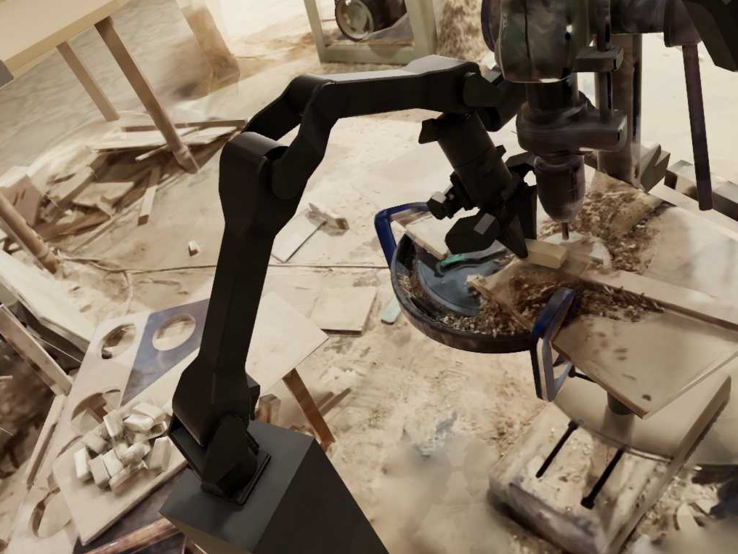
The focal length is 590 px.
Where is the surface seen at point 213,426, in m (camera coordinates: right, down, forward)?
(-0.155, 0.149, 0.593)

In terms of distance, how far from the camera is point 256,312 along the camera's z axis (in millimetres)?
593

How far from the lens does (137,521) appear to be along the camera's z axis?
0.973 metres

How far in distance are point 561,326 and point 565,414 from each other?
708mm

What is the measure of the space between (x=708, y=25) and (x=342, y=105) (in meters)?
0.316

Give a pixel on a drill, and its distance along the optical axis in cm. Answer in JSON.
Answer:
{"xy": [564, 144], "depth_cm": 61.3}

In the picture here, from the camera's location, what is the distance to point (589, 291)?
0.736m

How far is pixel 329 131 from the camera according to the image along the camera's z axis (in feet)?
1.833

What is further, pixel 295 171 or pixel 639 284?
pixel 639 284

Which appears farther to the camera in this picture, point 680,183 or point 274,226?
point 680,183

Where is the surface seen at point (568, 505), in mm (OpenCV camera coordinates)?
(402, 461, 1198)

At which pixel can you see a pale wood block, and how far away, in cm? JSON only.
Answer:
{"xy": [550, 254], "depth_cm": 75.6}

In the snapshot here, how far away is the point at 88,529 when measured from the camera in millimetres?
972

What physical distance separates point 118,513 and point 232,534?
1.491 feet

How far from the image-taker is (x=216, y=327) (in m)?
0.586

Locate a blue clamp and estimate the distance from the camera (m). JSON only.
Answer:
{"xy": [542, 366], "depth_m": 0.715}

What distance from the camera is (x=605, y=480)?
1.211 m

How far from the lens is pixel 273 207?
1.771 feet

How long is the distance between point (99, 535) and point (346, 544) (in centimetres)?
45.2
